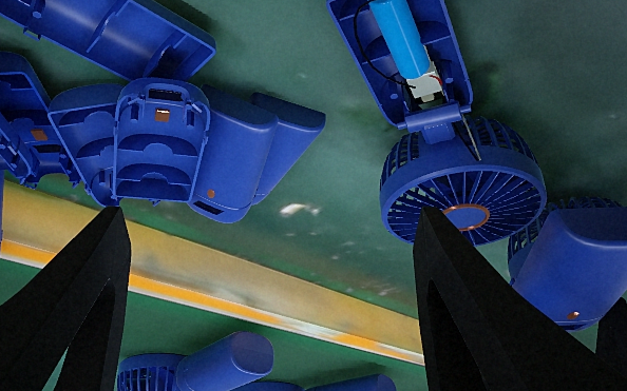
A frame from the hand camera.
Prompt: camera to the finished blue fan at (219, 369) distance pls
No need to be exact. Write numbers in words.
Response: forty-eight centimetres

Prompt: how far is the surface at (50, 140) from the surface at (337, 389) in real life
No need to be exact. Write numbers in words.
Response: thirty-eight centimetres

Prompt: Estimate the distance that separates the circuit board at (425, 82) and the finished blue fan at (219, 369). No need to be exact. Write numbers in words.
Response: thirty centimetres

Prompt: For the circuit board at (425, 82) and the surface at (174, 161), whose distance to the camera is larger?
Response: the surface at (174, 161)

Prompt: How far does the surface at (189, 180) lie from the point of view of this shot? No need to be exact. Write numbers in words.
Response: thirty-four centimetres

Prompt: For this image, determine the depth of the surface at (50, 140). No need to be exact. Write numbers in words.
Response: thirty-four centimetres

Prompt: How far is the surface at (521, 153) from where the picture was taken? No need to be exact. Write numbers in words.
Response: thirty-two centimetres

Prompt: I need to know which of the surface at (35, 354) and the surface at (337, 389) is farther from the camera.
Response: the surface at (337, 389)

